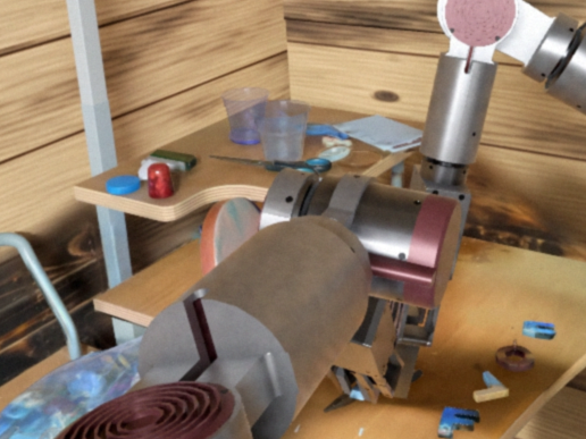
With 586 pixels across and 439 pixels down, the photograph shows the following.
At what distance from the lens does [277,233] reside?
1.499 ft

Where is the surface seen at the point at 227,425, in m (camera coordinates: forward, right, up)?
(0.321, -0.022, -0.071)

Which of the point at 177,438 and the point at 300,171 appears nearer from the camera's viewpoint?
the point at 177,438

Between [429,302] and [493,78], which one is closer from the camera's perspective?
[429,302]

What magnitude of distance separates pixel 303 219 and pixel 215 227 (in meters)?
0.58

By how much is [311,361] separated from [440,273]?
0.513 ft

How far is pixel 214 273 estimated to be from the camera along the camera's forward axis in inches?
16.29

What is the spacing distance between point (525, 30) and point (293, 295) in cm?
51.3

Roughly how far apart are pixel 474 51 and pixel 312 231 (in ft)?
1.33

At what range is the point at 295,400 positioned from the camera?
1.248 ft

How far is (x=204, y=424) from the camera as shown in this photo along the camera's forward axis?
321 millimetres

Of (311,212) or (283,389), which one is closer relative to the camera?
(283,389)

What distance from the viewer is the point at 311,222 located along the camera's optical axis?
487mm

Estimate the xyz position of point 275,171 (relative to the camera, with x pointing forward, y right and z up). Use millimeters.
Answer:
(1173, -22, 59)

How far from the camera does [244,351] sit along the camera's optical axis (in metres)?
0.38

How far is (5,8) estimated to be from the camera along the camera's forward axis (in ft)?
3.73

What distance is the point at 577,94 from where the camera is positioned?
820 mm
